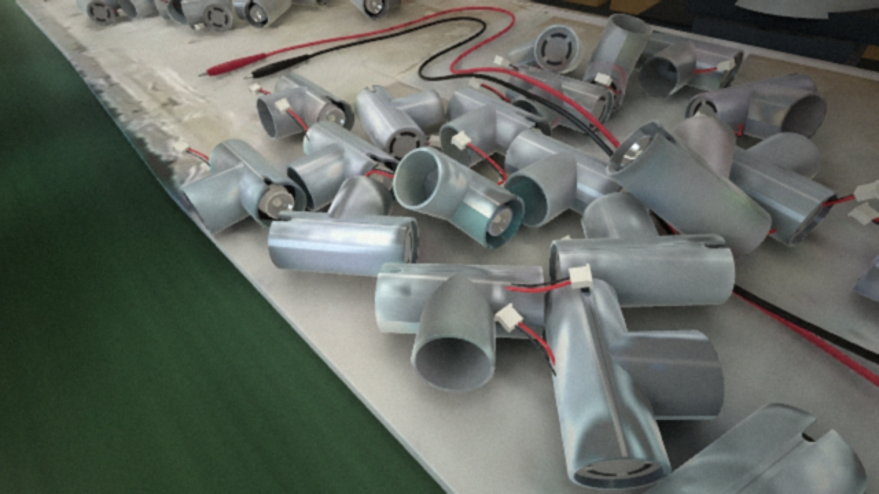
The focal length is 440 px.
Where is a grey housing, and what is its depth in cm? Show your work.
Position in the image: (239, 194)
Edge pixels: (181, 188), (289, 177)
Size in pixels = √((289 − 181)² + (188 − 177)²) = 109 px
Actual size ≈ 6.3 cm
Depth = focal length × actual size ÷ size in pixels = 440 × 6.3 ÷ 109 = 25.4 cm
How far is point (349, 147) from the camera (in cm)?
27.5
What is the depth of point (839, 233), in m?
0.234
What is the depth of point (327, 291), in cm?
23.6
